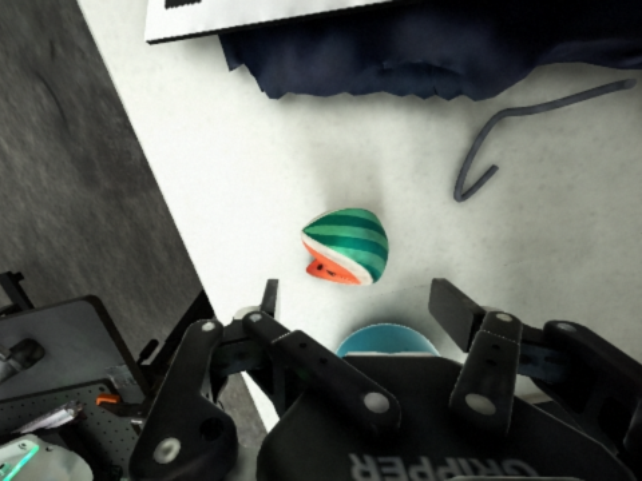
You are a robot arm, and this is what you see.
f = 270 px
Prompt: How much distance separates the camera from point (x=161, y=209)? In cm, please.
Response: 108.5 centimetres

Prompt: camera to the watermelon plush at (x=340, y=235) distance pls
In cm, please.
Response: 18.5 centimetres

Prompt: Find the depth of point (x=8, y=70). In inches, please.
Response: 34.5 inches

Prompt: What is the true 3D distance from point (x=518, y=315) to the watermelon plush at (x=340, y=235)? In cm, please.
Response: 22.8 centimetres

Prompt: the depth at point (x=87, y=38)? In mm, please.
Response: 875 millimetres

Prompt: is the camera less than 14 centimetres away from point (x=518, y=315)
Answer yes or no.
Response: no

